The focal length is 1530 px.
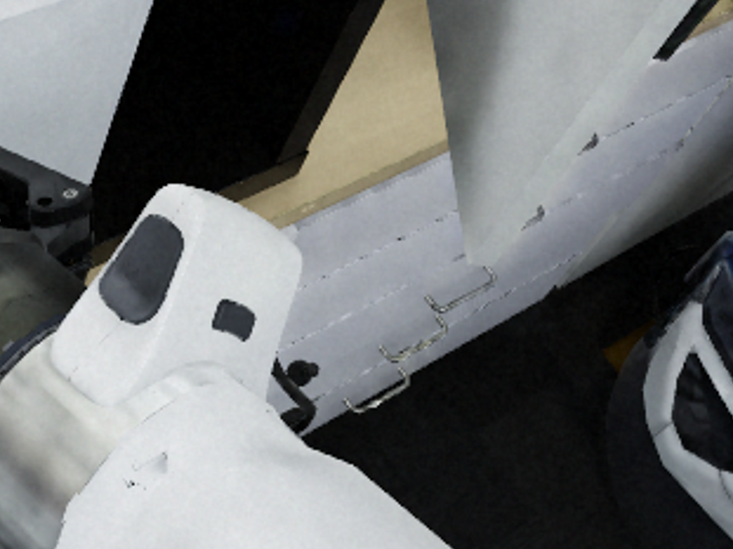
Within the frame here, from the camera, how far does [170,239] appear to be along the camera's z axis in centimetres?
44.6

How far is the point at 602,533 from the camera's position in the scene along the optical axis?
229.3 centimetres

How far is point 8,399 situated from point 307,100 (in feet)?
2.58

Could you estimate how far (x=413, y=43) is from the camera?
1.48 metres

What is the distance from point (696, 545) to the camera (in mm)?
2195

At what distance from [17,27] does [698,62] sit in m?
1.27

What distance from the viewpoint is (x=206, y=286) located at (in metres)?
0.45

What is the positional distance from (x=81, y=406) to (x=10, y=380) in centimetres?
2.6

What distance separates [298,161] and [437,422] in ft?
3.48

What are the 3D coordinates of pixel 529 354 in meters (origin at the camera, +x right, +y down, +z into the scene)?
(0.257, 0.126, 2.428)

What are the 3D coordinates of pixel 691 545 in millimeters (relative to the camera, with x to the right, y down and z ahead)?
(463, 386, 2201)

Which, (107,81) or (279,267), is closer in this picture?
(279,267)

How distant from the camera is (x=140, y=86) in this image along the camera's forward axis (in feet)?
4.18

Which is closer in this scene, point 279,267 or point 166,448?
point 166,448

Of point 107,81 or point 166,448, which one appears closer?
point 166,448

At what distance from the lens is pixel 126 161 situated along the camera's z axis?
1228 mm

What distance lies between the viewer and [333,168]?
1.36 m
